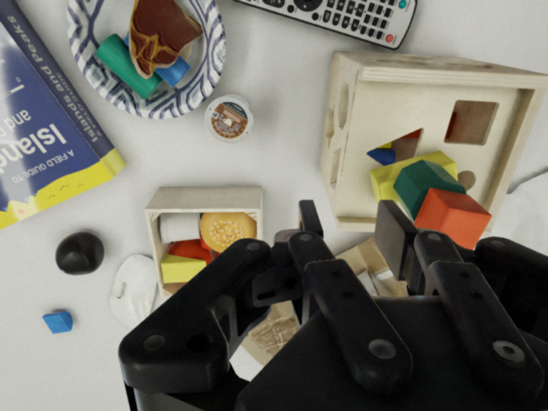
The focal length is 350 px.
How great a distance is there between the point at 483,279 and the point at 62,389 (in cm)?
76.4

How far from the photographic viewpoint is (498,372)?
0.066 meters

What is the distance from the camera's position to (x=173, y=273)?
0.440 meters

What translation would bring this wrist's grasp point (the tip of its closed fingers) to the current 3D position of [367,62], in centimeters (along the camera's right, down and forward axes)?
(3.8, -11.6, 10.2)

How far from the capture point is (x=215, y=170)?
44.0 centimetres

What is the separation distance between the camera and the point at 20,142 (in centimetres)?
37.4

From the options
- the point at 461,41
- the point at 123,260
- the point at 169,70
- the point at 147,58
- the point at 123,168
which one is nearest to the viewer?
the point at 147,58

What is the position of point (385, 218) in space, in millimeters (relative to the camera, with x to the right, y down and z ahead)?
(49, 6, 155)

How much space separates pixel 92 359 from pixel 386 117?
609 mm

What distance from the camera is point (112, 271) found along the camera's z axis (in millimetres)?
513

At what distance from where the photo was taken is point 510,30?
0.369 m

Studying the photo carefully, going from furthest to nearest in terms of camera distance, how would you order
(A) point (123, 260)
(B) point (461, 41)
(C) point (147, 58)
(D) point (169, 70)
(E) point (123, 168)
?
1. (A) point (123, 260)
2. (E) point (123, 168)
3. (B) point (461, 41)
4. (D) point (169, 70)
5. (C) point (147, 58)

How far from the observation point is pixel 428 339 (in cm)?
8.1

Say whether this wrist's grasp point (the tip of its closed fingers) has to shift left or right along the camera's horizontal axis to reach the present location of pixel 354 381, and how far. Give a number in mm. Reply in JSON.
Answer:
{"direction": "left", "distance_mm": 18}

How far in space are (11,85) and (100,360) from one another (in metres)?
0.461

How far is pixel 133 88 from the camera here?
0.360 m

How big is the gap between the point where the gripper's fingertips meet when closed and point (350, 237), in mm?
329

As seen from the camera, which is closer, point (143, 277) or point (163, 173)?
point (163, 173)

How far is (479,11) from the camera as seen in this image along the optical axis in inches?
14.18

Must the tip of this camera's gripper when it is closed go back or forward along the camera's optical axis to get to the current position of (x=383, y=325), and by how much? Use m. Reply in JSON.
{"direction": "back", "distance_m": 0.094}

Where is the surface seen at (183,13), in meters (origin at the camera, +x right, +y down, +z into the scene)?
(-0.090, -0.189, 0.347)

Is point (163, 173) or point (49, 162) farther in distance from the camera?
point (163, 173)

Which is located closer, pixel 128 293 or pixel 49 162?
pixel 49 162

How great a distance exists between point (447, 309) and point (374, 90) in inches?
8.60

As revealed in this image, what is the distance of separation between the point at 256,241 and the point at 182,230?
0.327 m

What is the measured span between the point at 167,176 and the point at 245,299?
35.4 centimetres

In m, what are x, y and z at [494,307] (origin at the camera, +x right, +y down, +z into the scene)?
(0.051, 0.024, 0.081)
